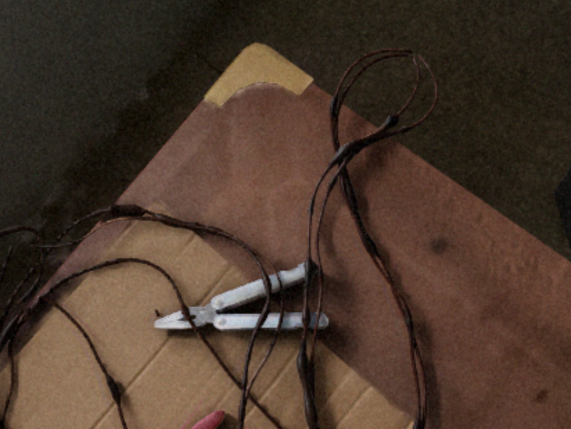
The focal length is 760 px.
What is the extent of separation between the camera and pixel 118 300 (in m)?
0.661

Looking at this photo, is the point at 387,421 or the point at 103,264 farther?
the point at 103,264

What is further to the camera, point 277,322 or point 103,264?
point 103,264

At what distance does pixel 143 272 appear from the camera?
66.4 centimetres

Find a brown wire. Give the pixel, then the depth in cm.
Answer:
(333,182), 64.9 cm

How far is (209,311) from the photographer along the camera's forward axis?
0.634m

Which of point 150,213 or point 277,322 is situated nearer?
point 277,322

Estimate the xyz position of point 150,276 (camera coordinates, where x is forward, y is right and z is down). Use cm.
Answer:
(66.2, -11.8, 5.4)

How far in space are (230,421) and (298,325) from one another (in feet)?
0.312

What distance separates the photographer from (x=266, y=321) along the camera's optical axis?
0.621 metres

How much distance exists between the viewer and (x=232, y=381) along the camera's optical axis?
62.8 centimetres

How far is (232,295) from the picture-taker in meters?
0.631

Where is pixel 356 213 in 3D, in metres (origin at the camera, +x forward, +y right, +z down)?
(0.643, 0.060, -0.001)

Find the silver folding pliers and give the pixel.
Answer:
(221, 324)

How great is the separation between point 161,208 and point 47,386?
17.9cm

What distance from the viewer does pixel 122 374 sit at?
64.3 cm

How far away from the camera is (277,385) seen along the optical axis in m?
0.622

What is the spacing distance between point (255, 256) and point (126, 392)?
0.516 ft

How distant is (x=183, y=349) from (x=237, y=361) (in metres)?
0.048
